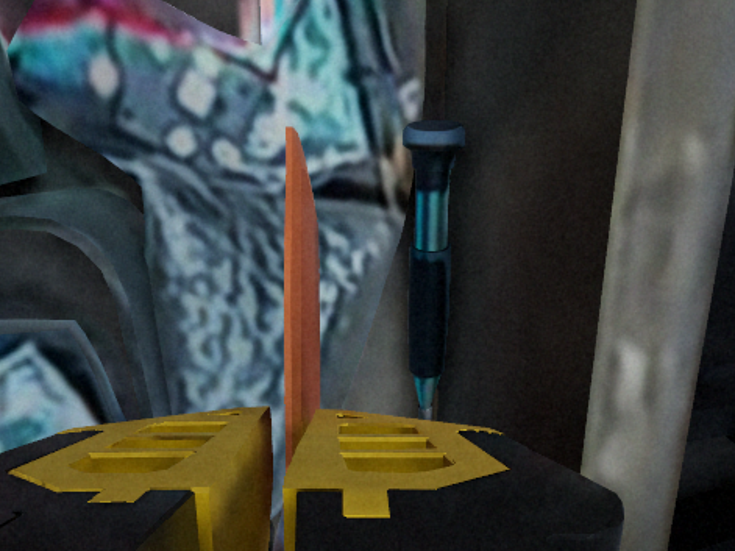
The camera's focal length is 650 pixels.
### Which of the orange packet near (301, 395) and the dark screwdriver near (428, 144) is at the greater distance from the camera?
The dark screwdriver.

### Which of the surface at (631, 50) and the surface at (144, 509) is at the greater distance from the camera?
The surface at (631, 50).

### Which of the surface at (542, 50) and the surface at (262, 284) is at the greater distance from the camera?
The surface at (262, 284).

### Which of the surface at (445, 10) and the surface at (690, 341) is at the greater distance from the camera?
The surface at (445, 10).

### Say how far the surface at (144, 509) is from the orange packet near (301, 395).
54 mm.

